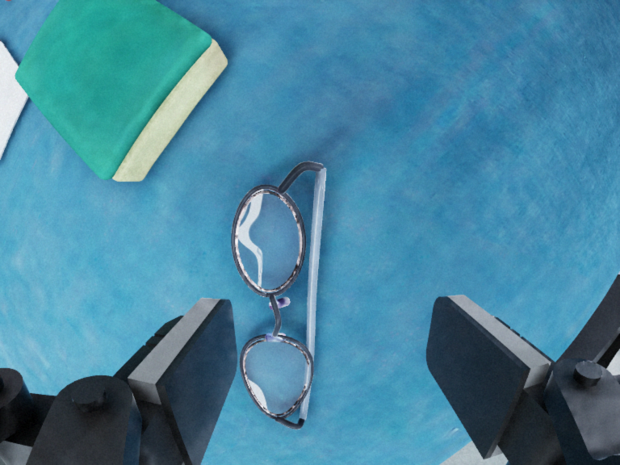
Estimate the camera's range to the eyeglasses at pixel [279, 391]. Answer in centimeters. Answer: About 13.7 cm
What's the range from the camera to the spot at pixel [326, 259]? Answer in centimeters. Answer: About 13.2 cm
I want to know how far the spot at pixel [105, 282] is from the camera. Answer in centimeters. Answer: About 13.3 cm
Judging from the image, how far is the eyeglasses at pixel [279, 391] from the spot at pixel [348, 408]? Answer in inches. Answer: About 1.7 in
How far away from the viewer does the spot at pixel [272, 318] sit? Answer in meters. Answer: About 0.136 m
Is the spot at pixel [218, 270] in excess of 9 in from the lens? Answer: No
